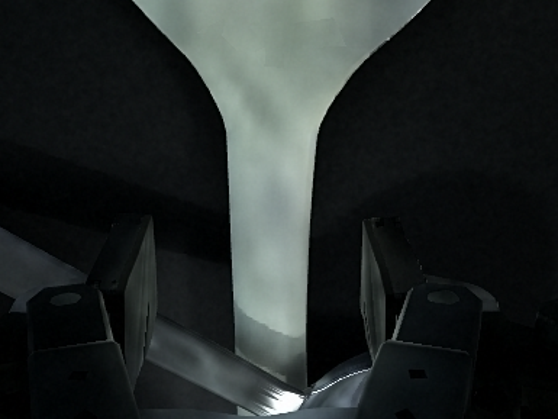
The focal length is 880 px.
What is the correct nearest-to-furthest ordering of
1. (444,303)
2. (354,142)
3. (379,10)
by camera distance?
(444,303), (379,10), (354,142)

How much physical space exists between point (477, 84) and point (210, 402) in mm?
118

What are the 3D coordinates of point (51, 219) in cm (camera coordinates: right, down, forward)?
(-6.1, 0.3, 23.8)

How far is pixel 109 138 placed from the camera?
230 millimetres

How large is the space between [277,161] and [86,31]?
5.8cm

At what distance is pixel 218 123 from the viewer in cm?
22.9

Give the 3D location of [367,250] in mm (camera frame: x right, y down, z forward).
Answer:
(17, 8, 167)

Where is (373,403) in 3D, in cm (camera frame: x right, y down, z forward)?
(1.1, 2.2, 10.0)

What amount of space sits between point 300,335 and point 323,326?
0.02 meters

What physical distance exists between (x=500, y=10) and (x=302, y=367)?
0.342 ft

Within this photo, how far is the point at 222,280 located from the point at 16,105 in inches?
2.84

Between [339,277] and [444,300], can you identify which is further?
[339,277]

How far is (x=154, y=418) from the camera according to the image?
0.356 ft

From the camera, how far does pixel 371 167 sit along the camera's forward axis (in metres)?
0.23

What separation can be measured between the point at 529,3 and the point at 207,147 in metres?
0.09

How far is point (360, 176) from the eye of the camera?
23.5 centimetres

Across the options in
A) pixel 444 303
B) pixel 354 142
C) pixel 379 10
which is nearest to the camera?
pixel 444 303

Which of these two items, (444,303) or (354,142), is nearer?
(444,303)

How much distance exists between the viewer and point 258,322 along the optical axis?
0.23 m

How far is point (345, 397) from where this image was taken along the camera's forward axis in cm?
25.1

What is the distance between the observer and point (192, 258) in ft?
0.80

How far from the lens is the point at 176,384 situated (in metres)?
0.26
